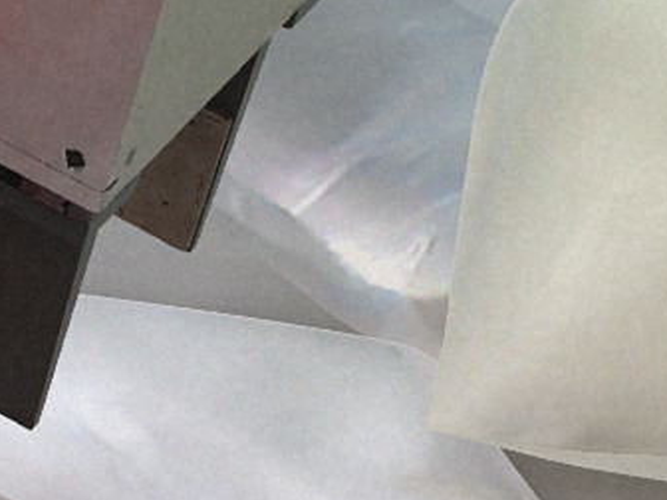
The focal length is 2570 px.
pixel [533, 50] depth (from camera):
32.5 inches
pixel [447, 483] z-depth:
30.0 inches
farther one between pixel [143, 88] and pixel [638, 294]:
pixel [638, 294]
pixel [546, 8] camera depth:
32.9 inches
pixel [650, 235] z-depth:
29.9 inches
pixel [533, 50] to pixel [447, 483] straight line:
5.9 inches
